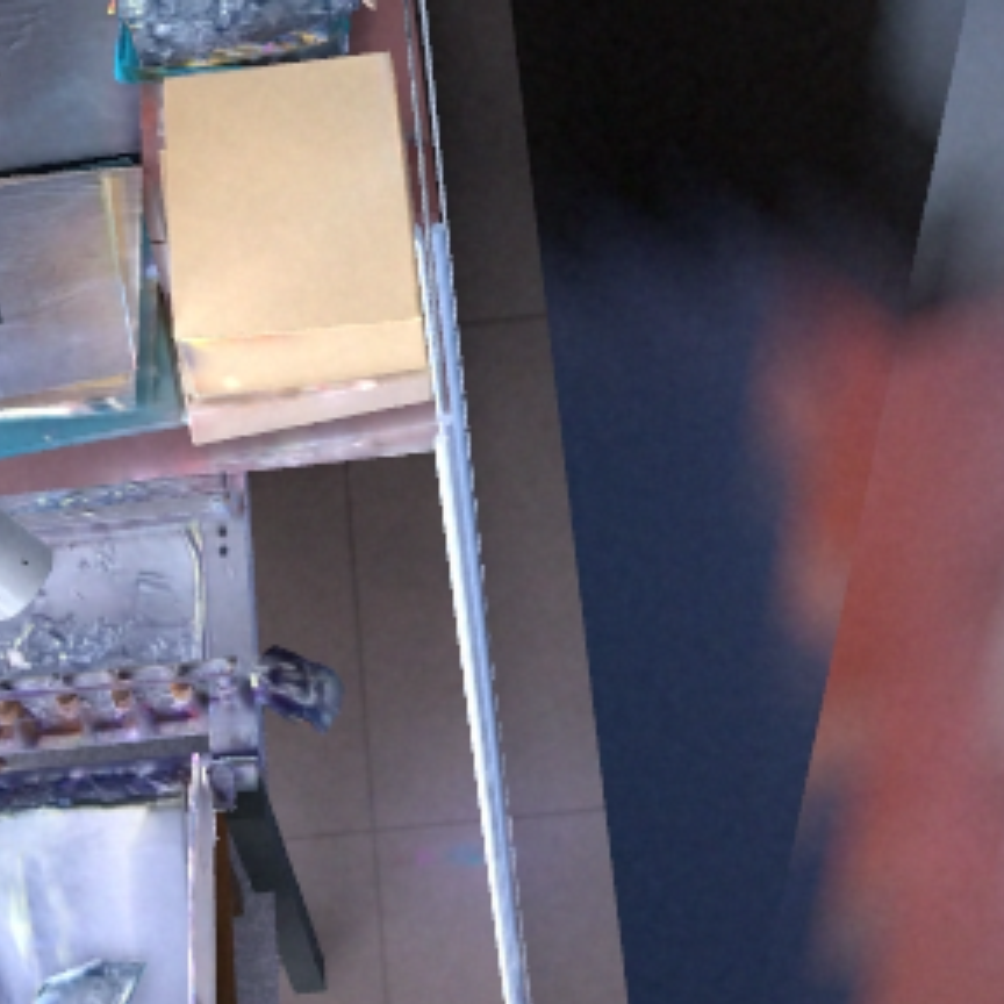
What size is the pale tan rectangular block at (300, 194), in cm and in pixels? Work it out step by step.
Real size ≈ 19.6 cm
Edges: (167, 206), (403, 185)
Size in pixels = sqrt((403 - 167)^2 + (206 - 185)^2) = 237 px
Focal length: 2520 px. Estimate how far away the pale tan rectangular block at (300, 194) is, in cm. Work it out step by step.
Distance from the camera = focal length * real size / size in pixels = 2520 * 19.6 / 237 = 208.4 cm
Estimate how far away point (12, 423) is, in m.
2.125
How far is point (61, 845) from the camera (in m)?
2.061
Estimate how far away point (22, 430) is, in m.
2.120
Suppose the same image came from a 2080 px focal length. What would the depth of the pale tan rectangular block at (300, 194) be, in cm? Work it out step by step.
Distance from the camera = focal length * real size / size in pixels = 2080 * 19.6 / 237 = 172.0 cm
